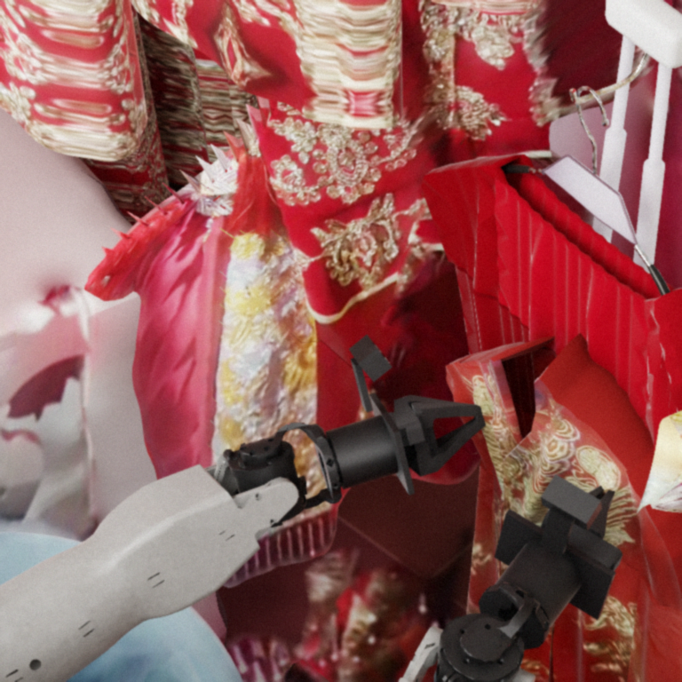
### What distance separates the rounded block at (634, 16) from point (555, 502)? In feet, please.
~1.3 feet

### How far is the pink red satin skirt at (168, 258) to point (680, 590)? In feet, please.
~2.0 feet

### Which of the pink red satin skirt at (168, 258) or the rounded block at (634, 16) is the shorter distance from the camera?
the rounded block

### For point (295, 496) and point (555, 502), which is farther from the camera?
point (295, 496)

### Relative to the camera, is point (154, 141) farther off than point (326, 179)? Answer yes or no.
yes

### how far behind point (680, 590), depth-wise, is point (215, 398)? In feet, please.
~1.1 feet

### Give the depth of point (542, 72) relative to the camera. In feet, please.
~5.8 feet

